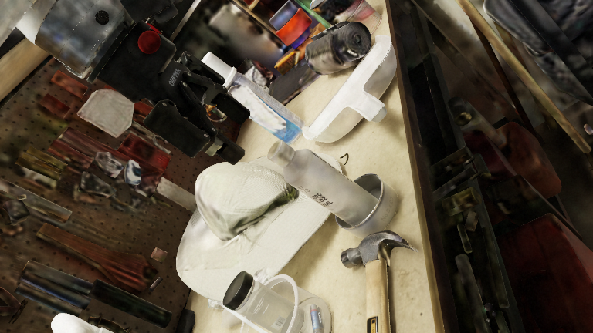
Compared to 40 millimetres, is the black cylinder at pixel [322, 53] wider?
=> yes
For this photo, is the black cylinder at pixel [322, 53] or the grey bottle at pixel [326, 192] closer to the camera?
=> The grey bottle is in front.
